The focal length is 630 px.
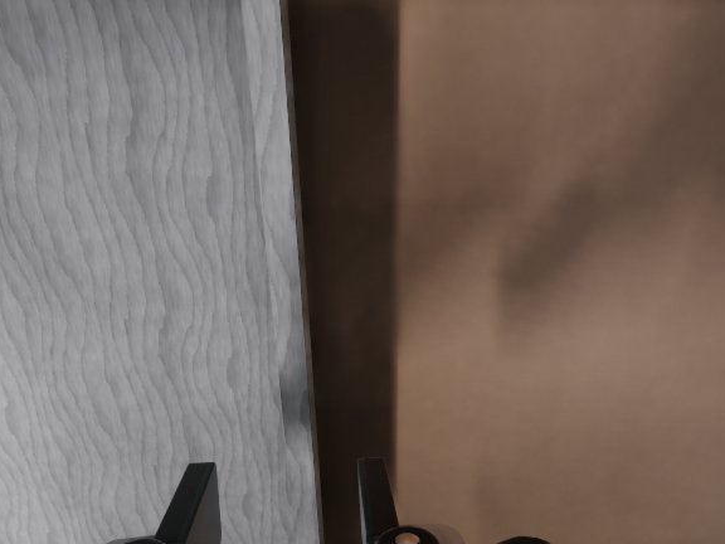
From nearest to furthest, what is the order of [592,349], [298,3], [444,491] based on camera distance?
1. [298,3]
2. [592,349]
3. [444,491]

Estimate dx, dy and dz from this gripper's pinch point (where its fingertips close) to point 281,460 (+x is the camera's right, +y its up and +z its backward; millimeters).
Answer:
(-12, -13, -73)

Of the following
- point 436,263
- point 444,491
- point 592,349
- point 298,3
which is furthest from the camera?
point 444,491

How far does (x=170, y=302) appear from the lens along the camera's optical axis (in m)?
0.199

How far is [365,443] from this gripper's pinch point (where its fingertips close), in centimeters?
8.2

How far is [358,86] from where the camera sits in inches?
6.94

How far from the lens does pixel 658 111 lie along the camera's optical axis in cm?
18.7

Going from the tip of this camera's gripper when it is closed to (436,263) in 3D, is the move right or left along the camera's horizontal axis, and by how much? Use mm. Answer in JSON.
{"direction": "right", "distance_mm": 42}

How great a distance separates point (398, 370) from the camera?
0.735 feet

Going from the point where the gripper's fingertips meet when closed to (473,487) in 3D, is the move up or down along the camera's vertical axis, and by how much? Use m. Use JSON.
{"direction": "down", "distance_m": 0.029}

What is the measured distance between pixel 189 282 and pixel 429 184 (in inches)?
3.19

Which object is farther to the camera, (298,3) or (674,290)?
(674,290)

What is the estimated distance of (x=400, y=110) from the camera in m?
0.180

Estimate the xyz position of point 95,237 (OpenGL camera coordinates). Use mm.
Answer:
(-81, 11, -186)

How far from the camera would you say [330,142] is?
0.183 meters

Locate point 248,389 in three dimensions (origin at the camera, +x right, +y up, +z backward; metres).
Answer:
(-0.040, -0.041, -0.217)

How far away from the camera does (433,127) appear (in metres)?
0.184

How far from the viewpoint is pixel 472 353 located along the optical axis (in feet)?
0.731

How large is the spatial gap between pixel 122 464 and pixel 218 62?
0.151m

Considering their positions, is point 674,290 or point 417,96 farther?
point 674,290

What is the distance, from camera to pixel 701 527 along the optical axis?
27.4cm

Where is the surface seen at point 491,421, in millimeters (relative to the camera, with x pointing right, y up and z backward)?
(48, -56, -238)

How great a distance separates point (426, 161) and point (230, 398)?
0.347ft

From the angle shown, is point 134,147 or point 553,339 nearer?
point 134,147

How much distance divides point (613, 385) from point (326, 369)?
105 mm

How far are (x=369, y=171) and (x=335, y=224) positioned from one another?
2.0 cm

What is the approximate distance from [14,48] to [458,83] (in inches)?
4.71
